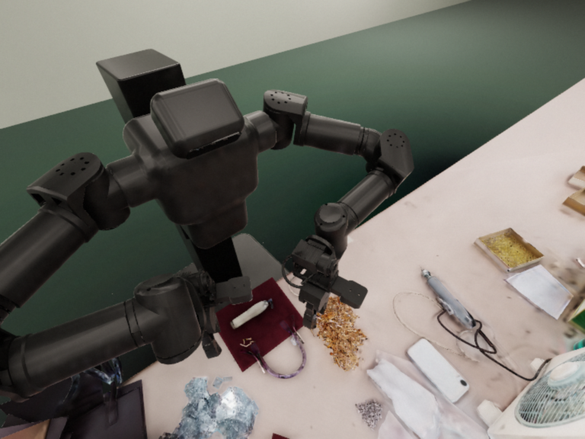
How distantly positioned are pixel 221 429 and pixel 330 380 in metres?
0.286

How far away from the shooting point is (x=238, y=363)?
2.515ft

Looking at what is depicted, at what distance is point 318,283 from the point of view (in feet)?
2.117

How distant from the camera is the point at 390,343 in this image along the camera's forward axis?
2.604 ft

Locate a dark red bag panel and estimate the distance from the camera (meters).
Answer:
[286,321], 0.844 meters

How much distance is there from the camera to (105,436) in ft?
2.171

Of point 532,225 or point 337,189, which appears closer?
point 532,225

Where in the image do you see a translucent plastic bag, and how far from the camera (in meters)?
(461,429), 0.640 meters

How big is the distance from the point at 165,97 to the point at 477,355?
3.143 feet

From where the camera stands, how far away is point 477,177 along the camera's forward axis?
127.2 centimetres

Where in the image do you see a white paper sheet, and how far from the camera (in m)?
(550,302), 0.856 m

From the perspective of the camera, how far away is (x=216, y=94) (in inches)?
20.58

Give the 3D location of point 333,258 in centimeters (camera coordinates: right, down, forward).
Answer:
(8.6, 8.2, 59.6)

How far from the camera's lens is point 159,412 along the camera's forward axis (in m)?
0.699

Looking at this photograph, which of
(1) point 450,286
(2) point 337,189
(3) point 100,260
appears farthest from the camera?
(2) point 337,189

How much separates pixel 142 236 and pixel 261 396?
174.1cm

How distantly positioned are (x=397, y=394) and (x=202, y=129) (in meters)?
0.726

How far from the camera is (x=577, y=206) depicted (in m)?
1.098

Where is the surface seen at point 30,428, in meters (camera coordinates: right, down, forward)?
(-0.552, 0.440, 0.597)

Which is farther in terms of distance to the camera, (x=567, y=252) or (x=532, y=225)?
(x=532, y=225)
